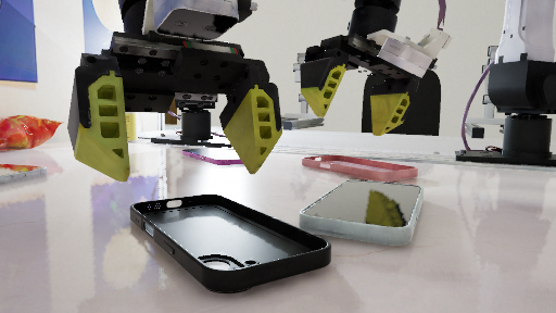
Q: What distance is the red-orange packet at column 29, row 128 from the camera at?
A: around 69 centimetres
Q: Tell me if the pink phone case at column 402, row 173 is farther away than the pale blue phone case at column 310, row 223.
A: yes
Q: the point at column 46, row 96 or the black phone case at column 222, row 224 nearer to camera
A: the black phone case at column 222, row 224
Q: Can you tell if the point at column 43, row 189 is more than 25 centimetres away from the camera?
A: yes
